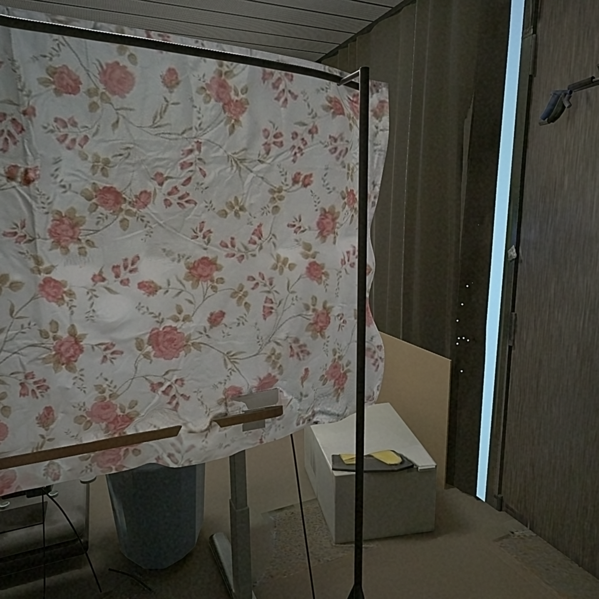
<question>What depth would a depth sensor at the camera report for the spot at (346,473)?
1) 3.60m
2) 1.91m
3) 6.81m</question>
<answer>2)</answer>
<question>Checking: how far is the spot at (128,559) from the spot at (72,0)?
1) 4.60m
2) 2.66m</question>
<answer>2)</answer>
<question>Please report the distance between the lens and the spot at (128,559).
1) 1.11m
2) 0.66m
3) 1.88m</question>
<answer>3)</answer>
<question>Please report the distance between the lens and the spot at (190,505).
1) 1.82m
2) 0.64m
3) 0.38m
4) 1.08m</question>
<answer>1)</answer>
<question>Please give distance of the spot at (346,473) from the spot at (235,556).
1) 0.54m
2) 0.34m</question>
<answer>1)</answer>
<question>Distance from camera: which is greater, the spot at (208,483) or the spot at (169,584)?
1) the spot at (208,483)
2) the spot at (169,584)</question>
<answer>1)</answer>
